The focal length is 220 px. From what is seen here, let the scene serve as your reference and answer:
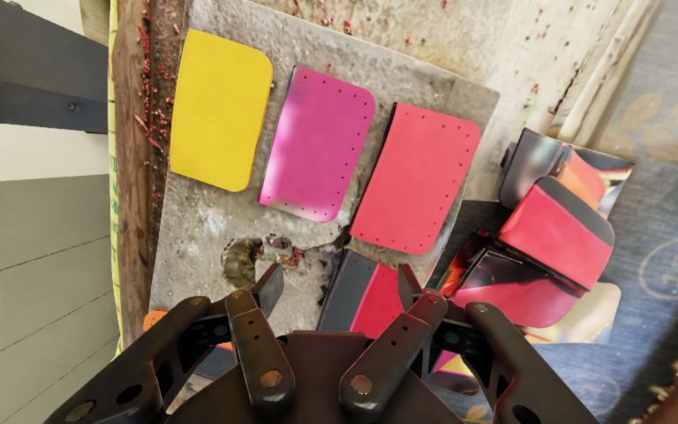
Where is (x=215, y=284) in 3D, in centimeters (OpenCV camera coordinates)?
(-12.6, 7.4, 22.4)

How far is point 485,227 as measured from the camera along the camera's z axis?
23.4 centimetres

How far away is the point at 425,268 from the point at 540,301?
0.12 meters

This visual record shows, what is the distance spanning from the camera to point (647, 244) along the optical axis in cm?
22.6

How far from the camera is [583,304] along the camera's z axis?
233 mm

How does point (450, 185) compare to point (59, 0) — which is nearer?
point (450, 185)

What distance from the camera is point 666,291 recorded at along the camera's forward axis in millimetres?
236

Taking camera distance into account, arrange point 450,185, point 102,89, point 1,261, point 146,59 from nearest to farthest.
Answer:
1. point 450,185
2. point 146,59
3. point 102,89
4. point 1,261

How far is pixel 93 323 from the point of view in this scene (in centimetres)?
106.4

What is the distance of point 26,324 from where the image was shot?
82.5cm

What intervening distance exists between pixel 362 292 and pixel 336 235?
58mm

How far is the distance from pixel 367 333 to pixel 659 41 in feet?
1.17

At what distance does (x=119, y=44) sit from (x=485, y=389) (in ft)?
1.20

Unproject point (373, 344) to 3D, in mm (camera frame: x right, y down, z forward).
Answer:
(12, 45, 74)

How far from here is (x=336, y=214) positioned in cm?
19.5

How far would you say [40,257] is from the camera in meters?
0.83

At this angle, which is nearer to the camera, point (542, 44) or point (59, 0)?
point (542, 44)
